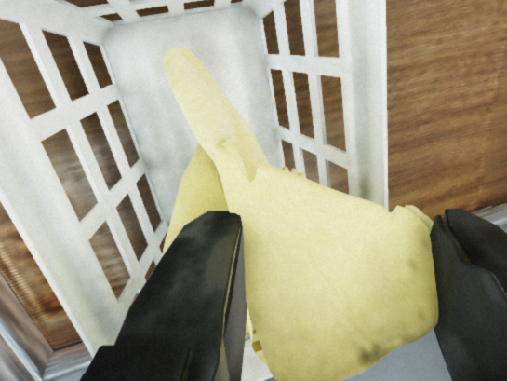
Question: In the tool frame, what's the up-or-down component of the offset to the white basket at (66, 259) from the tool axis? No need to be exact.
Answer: 1 cm down in the wrist view.

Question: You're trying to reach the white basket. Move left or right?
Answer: I'd say left.

